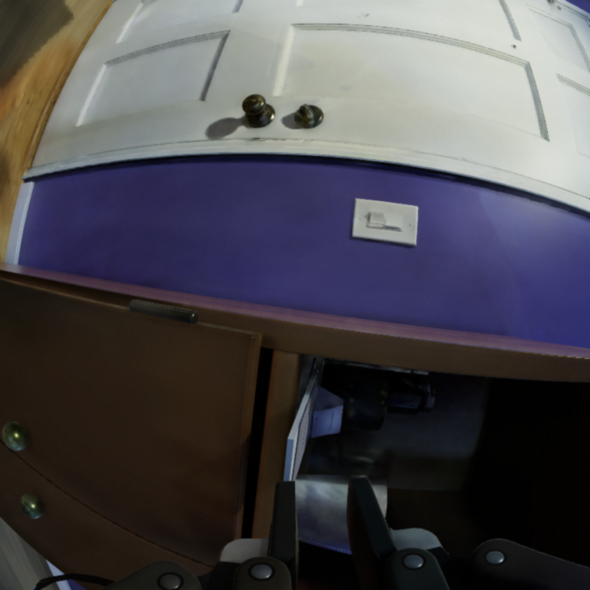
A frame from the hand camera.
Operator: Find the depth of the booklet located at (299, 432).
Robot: approx. 5 inches
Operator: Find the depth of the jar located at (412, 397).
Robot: approx. 16 inches
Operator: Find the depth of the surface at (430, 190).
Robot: approx. 21 inches
